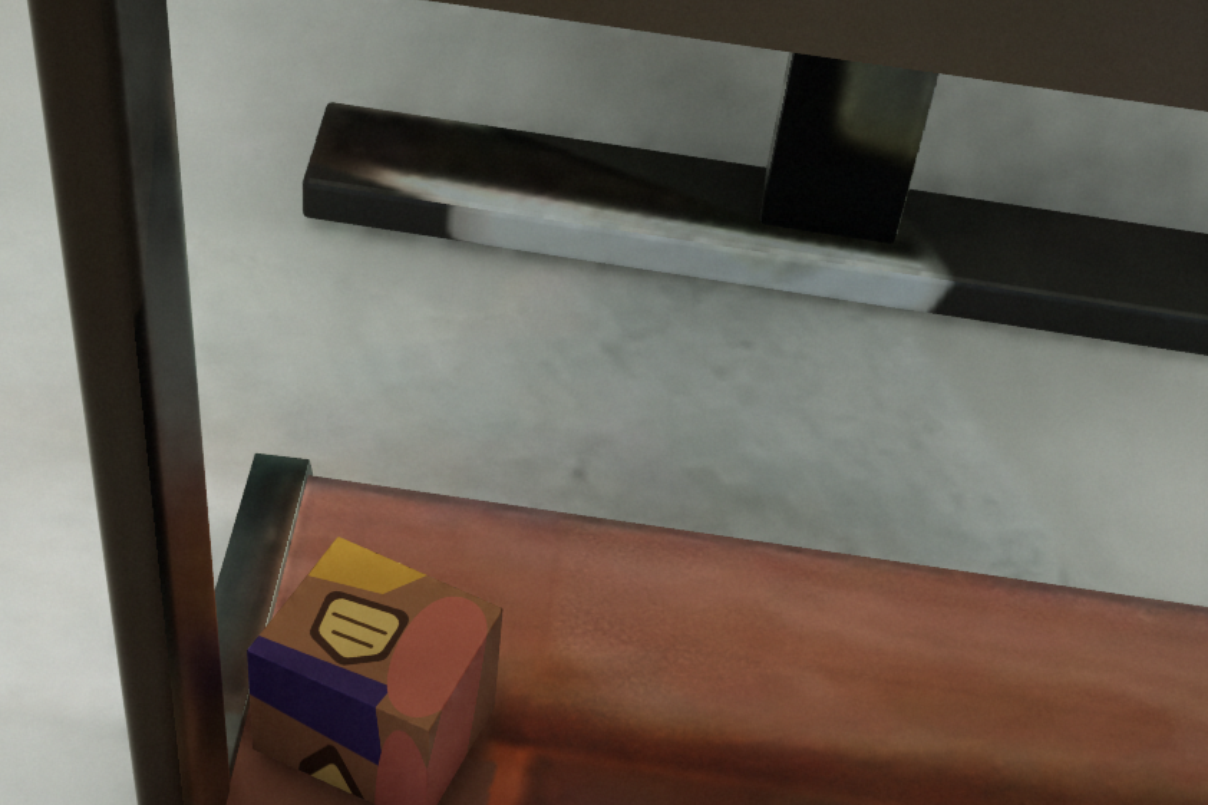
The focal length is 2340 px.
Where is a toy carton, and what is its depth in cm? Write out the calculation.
Location: (386, 689)
Endpoints: (324, 781), (418, 572)
Size in the image = √((418 − 324)² + (781 − 572)²) = 229 px
Physical size ≈ 10.2 cm
Depth = focal length × physical size / size in the image = 2340 × 10.2 / 229 = 104.2 cm
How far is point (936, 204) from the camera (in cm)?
130.3
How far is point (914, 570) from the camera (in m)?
1.12
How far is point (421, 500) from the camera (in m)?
1.14
